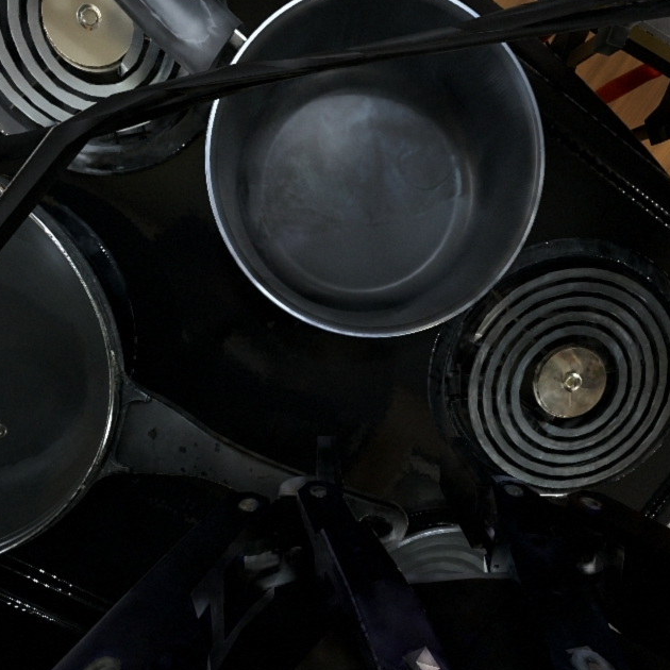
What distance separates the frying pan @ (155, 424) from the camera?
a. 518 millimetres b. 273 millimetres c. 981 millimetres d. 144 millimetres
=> b
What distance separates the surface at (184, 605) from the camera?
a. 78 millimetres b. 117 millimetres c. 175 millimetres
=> a
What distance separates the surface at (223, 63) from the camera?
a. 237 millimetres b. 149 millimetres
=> a
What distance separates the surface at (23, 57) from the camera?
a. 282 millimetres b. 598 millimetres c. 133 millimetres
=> a
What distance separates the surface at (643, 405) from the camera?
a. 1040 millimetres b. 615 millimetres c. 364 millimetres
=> c
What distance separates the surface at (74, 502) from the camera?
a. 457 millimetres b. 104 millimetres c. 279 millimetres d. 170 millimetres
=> c
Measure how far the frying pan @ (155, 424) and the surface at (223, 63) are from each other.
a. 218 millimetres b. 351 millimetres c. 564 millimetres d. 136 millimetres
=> a
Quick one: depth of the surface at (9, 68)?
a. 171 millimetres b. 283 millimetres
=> b
